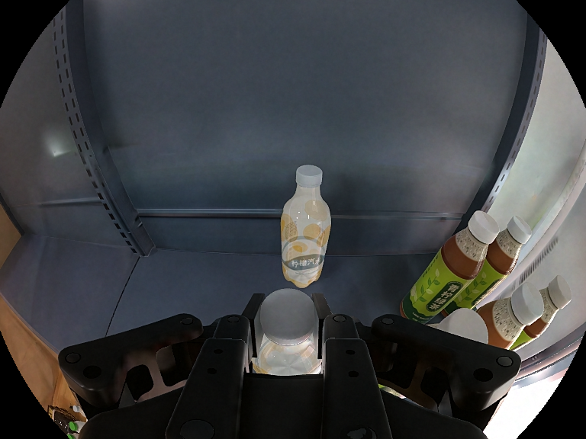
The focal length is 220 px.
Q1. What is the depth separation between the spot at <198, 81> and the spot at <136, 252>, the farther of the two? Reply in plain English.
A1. By about 174 mm.

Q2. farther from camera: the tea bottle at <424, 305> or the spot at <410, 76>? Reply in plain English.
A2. The tea bottle at <424, 305>, it's more distant.

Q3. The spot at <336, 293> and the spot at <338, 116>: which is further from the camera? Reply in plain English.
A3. It would be the spot at <336, 293>.

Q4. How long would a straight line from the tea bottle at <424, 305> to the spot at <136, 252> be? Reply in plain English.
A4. My estimate is 545 mm.

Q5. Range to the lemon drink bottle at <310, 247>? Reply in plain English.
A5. I'd estimate 274 mm.

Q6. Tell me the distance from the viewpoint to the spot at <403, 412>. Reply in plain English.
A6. Depth: 28 mm.

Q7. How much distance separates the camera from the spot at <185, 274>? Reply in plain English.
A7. 365 mm or so.

